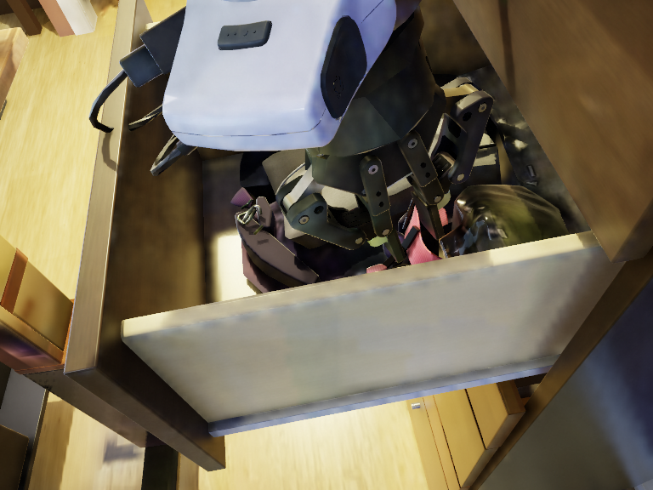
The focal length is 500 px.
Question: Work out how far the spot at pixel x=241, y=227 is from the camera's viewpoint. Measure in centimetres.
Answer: 45

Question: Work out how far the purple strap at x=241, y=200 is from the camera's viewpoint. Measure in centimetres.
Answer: 46

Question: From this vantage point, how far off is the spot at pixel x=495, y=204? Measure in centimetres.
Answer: 37

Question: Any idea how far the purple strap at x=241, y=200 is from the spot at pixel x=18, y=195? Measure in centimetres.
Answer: 157

